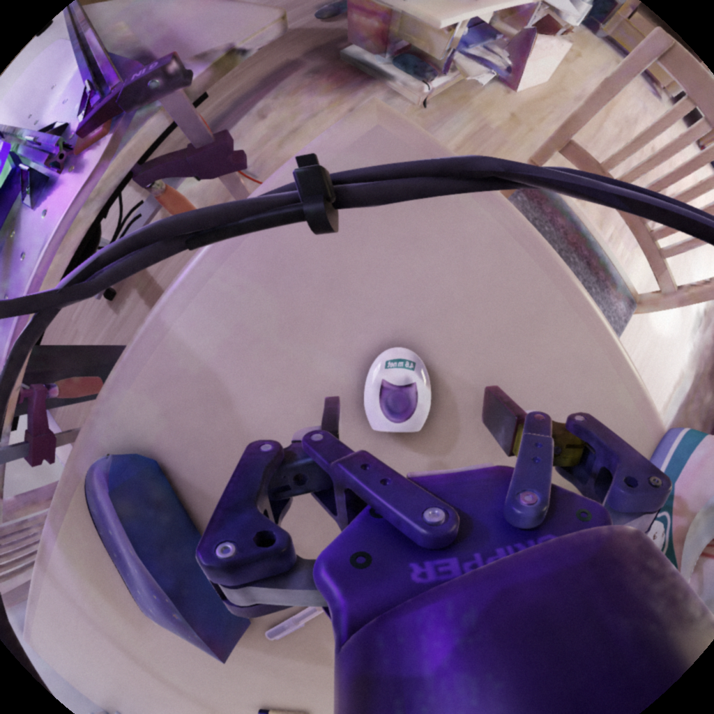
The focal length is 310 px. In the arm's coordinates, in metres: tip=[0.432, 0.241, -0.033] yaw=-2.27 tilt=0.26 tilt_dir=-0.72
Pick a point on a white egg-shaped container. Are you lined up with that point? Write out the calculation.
White egg-shaped container: at (397, 377)
Going straight down, the gripper lands at: (407, 398)
Error right in the image ≈ -0.005 m
Error up in the image ≈ 0.011 m
Image right, in the arm's axes = (cos(yaw), sin(yaw)) = (cos(-2.27), sin(-2.27)) = (-0.644, -0.765)
Image up, in the arm's axes = (-sin(yaw), cos(yaw)) = (0.765, -0.644)
Move = error right * image right + error up * image up = -0.005 * (-0.644, -0.765) + 0.011 * (0.765, -0.644) = (0.012, -0.003) m
New position = tip + move = (0.432, 0.241) + (0.012, -0.003) = (0.444, 0.238) m
Length of the move = sqrt(0.012^2 + (-0.003)^2) = 0.012 m
Lined up (within 0.02 m)? 0.012 < 0.02, so yes
